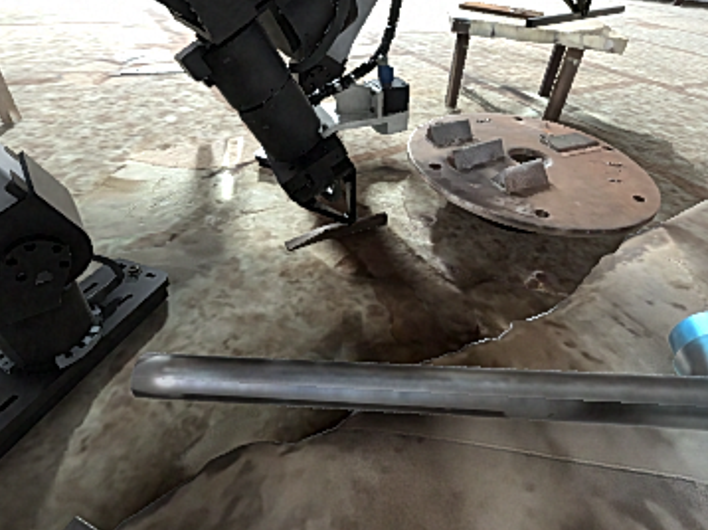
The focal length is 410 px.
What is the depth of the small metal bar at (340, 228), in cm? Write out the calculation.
Physical size: about 13.6 cm
Endpoints: (284, 244), (387, 216)
Size in the image = sqrt((387 - 284)^2 + (244 - 216)^2) = 107 px
Distance = focal length * physical size / size in the image = 410 * 13.6 / 107 = 52.1 cm
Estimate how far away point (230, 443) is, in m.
0.307
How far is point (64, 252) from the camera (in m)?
0.271
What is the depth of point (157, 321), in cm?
39.2
